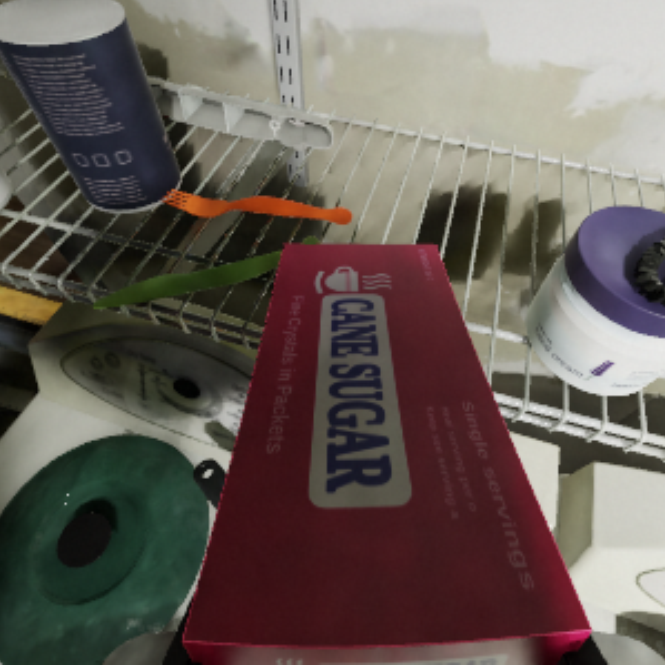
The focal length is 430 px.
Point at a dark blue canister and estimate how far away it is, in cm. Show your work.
Position in the image: (110, 165)
Opposite edges: (42, 126), (143, 66)
Span in pixels = sqrt((143 - 42)**2 + (126 - 66)**2) = 117 px
True span ~ 8.3 cm
Depth = focal length * true span / span in pixels = 430 * 8.3 / 117 = 30.5 cm
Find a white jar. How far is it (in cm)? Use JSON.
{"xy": [554, 316], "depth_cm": 27.3}
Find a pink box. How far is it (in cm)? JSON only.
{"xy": [417, 474], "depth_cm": 9.4}
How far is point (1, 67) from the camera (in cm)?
49.3
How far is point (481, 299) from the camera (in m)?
0.700
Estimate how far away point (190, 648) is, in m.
0.070
